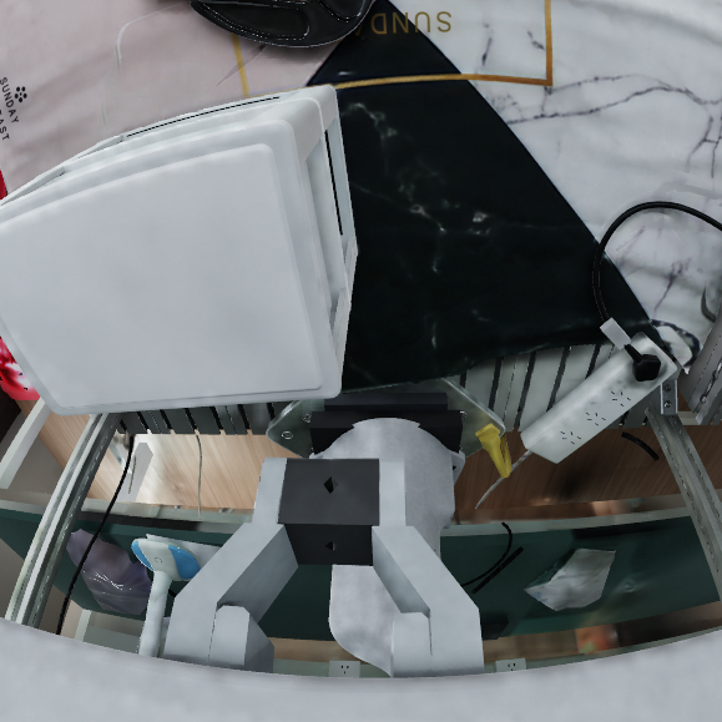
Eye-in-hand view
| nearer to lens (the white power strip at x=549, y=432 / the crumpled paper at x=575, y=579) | the white power strip |
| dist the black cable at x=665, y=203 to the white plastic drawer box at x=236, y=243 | 15.5 inches |
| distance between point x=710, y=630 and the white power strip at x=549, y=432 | 47.7 inches |
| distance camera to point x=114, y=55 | 12.3 inches |
